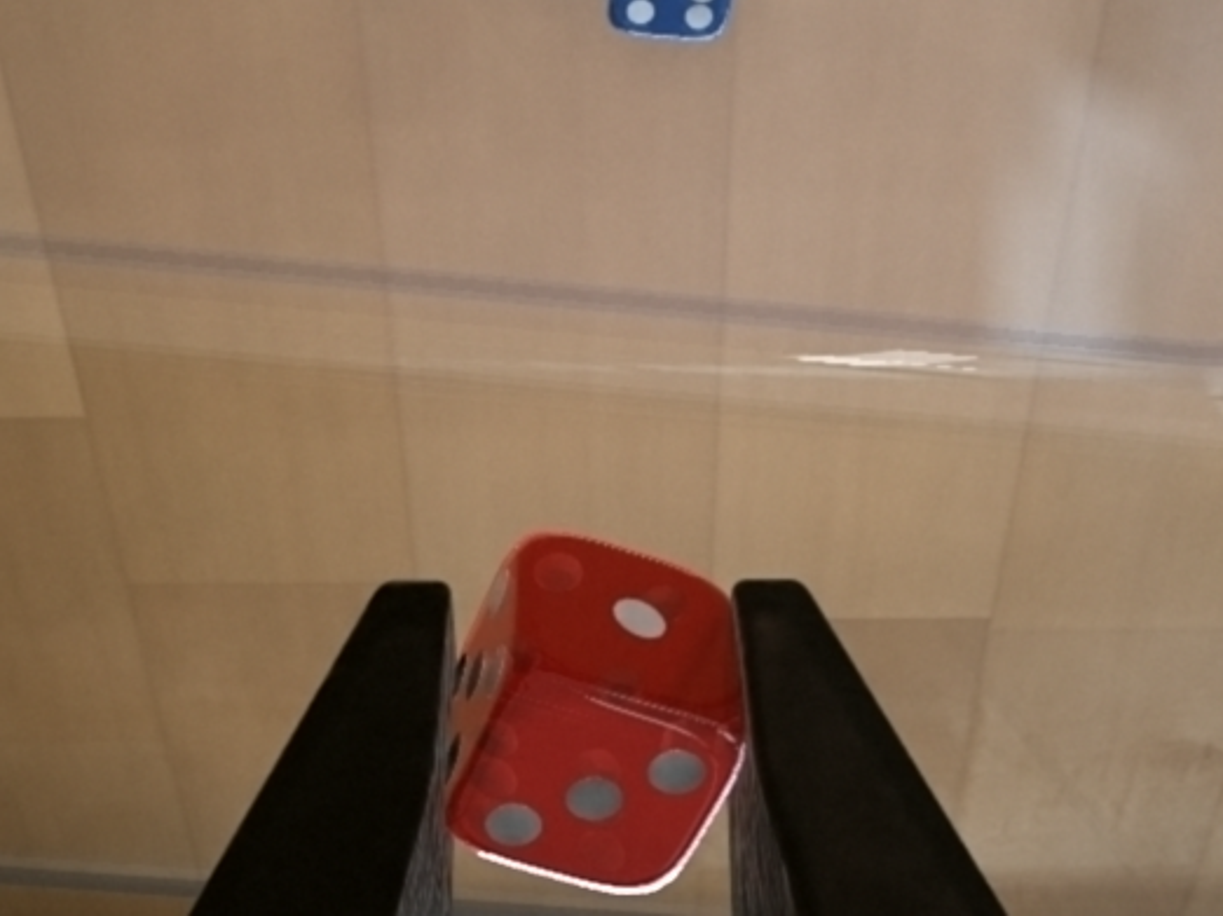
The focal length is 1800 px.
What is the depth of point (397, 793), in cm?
8.8
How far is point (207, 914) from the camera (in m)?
0.082
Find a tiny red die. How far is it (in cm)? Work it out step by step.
Location: (612, 659)
Endpoints: (553, 876), (644, 555)
Size in pixels = sqrt((644 - 553)**2 + (876 - 555)**2) = 334 px
Actual size ~ 1.8 cm
Distance = focal length * actual size / size in pixels = 1800 * 1.8 / 334 = 9.7 cm
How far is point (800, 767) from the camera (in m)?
0.089
